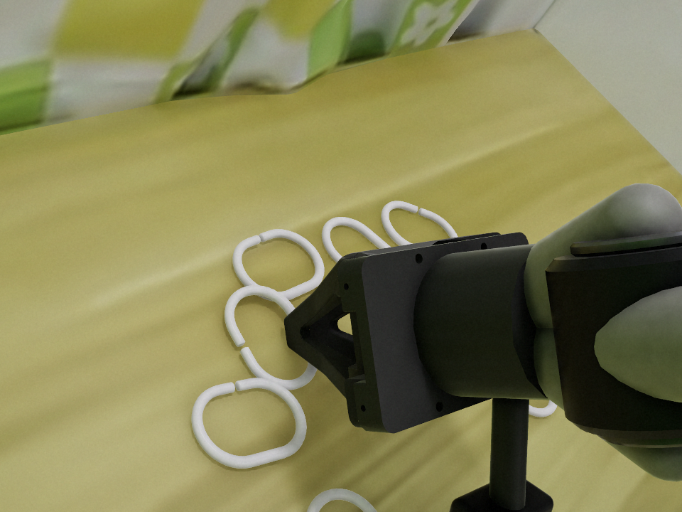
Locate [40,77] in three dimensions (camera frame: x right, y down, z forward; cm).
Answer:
(-13.8, -8.2, 40.8)

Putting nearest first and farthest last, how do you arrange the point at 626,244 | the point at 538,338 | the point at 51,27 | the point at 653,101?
the point at 626,244 → the point at 538,338 → the point at 51,27 → the point at 653,101

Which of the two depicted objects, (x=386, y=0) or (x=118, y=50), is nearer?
(x=118, y=50)

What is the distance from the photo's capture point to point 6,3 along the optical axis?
14.13 inches

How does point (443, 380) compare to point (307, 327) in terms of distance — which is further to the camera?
point (307, 327)

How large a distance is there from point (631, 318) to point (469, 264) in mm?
100

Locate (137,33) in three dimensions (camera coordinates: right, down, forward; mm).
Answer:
(-98, -107, 426)

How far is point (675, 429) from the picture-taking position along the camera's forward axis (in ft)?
0.766

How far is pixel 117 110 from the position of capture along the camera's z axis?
0.463 meters

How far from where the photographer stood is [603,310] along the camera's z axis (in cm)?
24.0

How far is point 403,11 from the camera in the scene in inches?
24.26

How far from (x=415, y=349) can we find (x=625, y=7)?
57.9 cm

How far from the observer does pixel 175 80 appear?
477 mm

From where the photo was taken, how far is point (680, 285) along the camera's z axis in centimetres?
23.2

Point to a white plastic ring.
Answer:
(231, 310)

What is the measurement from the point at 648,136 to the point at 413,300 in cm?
56.6

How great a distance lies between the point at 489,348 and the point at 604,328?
0.072 m

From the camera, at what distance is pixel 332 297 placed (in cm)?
37.4
